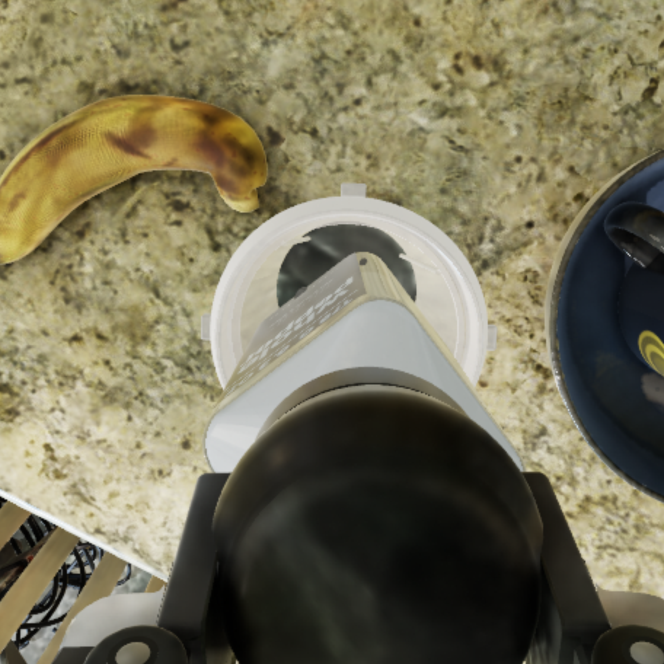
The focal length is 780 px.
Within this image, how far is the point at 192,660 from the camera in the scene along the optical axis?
4.13 inches

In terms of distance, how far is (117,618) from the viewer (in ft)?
0.356

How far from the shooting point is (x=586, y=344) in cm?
43.3

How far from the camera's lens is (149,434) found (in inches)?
18.16

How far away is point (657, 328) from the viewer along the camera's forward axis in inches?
14.78

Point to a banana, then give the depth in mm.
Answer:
[54, 172], 395 mm

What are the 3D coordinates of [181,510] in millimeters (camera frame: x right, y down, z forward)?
(-88, 103, 470)

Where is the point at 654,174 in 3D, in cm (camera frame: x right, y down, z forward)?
(16.8, -8.3, 40.0)

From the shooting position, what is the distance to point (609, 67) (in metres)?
0.415

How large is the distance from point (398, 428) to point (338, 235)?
0.299 metres

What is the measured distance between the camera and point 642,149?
42.4 centimetres

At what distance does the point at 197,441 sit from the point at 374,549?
14.36 inches

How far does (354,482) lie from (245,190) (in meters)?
0.316

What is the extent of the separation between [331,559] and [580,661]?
34 millimetres

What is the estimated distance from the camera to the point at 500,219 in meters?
0.433
